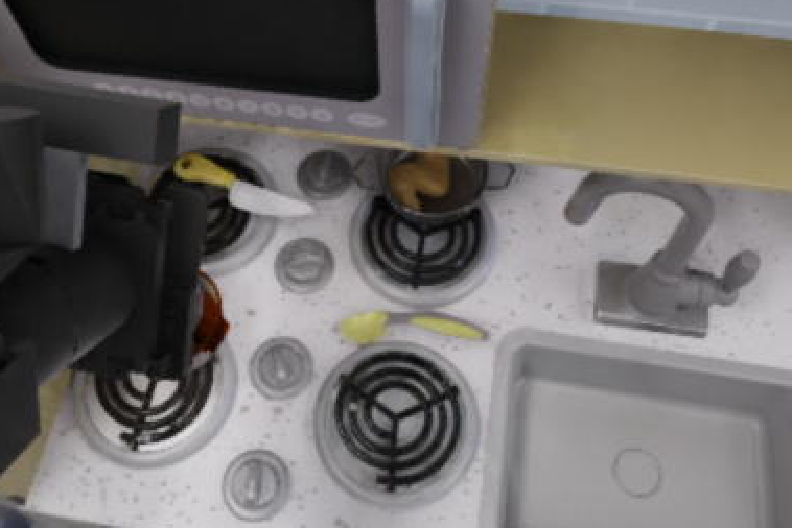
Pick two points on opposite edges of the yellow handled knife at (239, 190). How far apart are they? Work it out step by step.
True size ≈ 12.0 cm
Edges: (177, 162), (293, 214)
Size in pixels = √((293 - 177)² + (214 - 162)²) = 127 px
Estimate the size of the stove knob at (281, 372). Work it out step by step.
True size ≈ 3.4 cm
Edges: (281, 346), (281, 389)
Size in pixels = 389 - 346 = 43 px
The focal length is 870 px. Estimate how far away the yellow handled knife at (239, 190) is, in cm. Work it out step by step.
Distance = focal length × true size / size in pixels = 870 × 12.0 / 127 = 82.2 cm
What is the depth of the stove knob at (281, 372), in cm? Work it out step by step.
Distance = focal length × true size / size in pixels = 870 × 3.4 / 43 = 68.8 cm
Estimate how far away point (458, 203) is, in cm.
78.5
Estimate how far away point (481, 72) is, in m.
0.488
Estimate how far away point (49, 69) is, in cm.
56.1
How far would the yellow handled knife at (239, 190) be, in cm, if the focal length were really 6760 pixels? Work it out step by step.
Distance = focal length × true size / size in pixels = 6760 × 12.0 / 127 = 638.7 cm
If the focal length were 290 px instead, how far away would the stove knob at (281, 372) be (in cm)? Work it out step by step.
Distance = focal length × true size / size in pixels = 290 × 3.4 / 43 = 22.9 cm
